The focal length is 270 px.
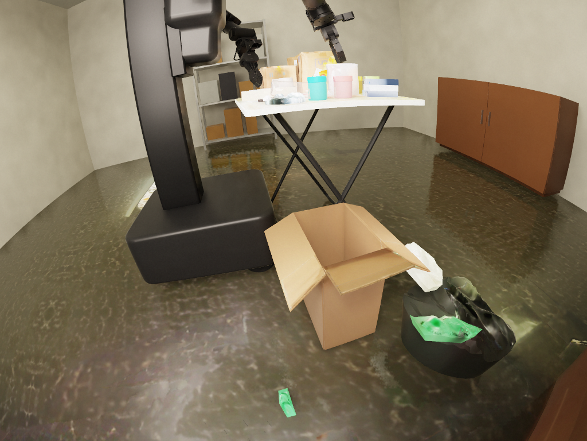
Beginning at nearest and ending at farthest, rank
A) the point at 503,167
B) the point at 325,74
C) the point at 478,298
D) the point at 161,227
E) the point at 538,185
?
1. the point at 478,298
2. the point at 161,227
3. the point at 325,74
4. the point at 538,185
5. the point at 503,167

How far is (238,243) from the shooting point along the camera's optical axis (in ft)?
3.241

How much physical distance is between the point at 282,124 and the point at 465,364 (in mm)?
908

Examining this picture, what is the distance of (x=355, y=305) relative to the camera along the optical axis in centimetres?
73.4

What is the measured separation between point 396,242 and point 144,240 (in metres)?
0.869

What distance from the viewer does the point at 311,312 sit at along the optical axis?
0.888 meters

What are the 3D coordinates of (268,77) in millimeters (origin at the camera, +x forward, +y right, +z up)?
(1233, -127, 724)

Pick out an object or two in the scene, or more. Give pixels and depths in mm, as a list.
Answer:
- open brown cardboard box (348, 256): 985 mm

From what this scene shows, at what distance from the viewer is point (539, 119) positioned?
4.545ft

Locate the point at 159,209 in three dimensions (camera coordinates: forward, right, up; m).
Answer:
(1.095, -0.598, 0.047)

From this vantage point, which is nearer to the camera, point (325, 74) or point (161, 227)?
point (161, 227)

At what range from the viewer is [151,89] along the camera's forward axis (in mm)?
843

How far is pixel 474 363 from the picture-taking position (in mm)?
551

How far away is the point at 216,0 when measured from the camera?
69.8cm

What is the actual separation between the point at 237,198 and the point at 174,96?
1.615ft

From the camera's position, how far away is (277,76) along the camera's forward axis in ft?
4.066

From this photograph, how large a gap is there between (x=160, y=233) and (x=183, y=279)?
0.223m

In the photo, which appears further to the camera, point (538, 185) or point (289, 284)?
point (538, 185)
